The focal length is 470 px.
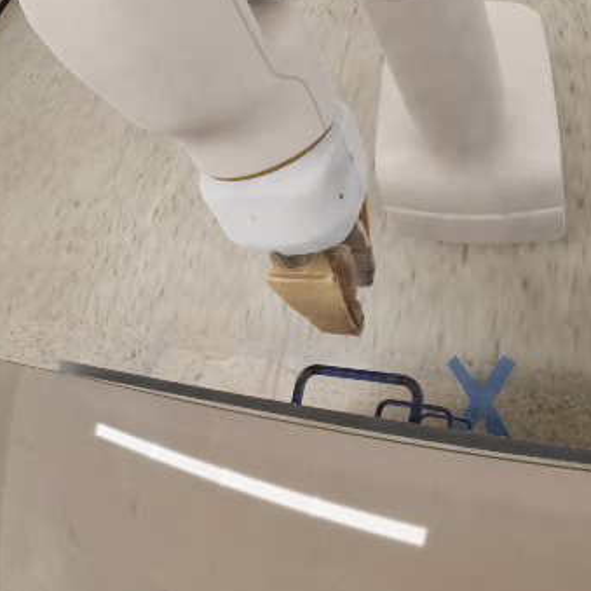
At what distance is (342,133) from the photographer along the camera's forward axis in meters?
0.23

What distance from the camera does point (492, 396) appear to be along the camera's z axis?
0.91 m

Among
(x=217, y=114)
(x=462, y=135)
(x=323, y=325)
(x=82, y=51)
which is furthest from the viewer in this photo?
(x=462, y=135)

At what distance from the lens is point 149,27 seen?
0.442ft

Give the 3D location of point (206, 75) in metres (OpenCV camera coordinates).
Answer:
(-0.032, -0.081, 0.159)

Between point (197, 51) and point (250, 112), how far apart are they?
0.04m

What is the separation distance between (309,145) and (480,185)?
68.0 cm

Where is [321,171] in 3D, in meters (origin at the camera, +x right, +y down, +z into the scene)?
(0.012, -0.058, 0.216)

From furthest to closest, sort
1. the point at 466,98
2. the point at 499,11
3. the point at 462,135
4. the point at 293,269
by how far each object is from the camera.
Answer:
1. the point at 499,11
2. the point at 462,135
3. the point at 466,98
4. the point at 293,269

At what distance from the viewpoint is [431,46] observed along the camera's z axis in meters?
0.53

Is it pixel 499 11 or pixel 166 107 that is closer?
pixel 166 107

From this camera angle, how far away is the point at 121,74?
0.15 m

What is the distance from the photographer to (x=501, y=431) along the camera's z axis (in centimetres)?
87.4

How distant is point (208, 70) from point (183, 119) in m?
0.03

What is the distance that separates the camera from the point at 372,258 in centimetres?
33.9

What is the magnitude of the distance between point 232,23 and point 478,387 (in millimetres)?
919

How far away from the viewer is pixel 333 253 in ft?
0.93

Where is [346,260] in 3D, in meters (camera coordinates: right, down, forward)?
(0.030, -0.021, 0.284)

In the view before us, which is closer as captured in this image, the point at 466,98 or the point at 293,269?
the point at 293,269

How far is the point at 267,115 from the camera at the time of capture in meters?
0.19

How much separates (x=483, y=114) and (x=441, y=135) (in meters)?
0.08

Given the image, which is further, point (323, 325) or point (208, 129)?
point (323, 325)

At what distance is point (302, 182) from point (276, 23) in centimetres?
7.4
